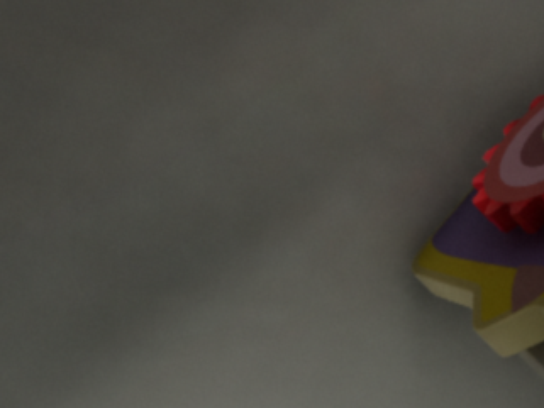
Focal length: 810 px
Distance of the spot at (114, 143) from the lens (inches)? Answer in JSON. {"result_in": 9.1}
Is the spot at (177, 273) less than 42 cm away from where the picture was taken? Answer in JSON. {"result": true}
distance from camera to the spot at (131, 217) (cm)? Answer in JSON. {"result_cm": 23.5}
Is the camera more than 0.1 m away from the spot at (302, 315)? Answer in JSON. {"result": true}
